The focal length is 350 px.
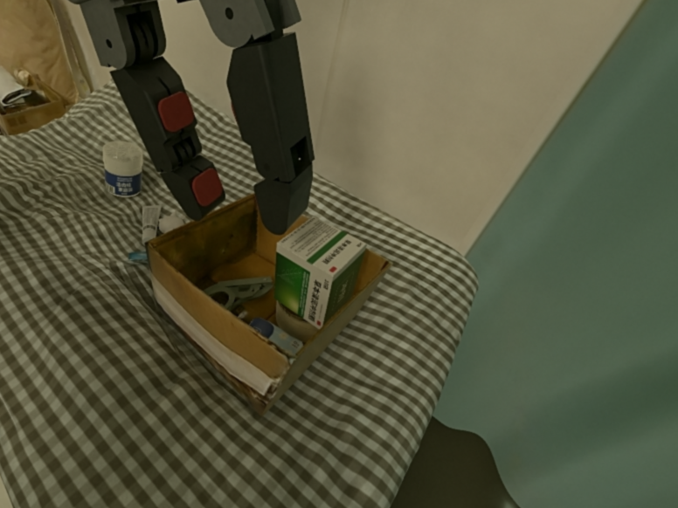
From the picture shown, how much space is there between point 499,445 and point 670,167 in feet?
2.57

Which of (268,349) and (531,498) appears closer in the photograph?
(268,349)

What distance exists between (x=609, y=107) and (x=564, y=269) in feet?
0.85

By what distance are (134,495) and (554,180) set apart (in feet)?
1.95

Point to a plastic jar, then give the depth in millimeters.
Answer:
[128, 165], 541 millimeters

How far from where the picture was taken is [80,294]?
0.35 m

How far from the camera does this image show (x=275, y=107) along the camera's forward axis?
0.717 ft

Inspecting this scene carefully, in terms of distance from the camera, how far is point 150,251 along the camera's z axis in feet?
1.16

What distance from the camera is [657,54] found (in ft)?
1.33

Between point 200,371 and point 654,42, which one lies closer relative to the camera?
point 200,371

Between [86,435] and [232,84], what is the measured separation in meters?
0.32

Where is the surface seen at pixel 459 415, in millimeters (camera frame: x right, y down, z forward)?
(290, 421, 972)

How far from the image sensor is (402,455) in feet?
1.22

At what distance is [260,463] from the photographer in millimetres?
309

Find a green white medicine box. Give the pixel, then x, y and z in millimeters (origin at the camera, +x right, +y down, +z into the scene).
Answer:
(320, 284), at (-27, 30, 350)

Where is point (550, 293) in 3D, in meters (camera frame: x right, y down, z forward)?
(0.343, 0.067, 0.656)

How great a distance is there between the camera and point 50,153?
0.59m

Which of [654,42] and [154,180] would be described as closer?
[654,42]

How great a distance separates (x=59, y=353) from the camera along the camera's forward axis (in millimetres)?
305
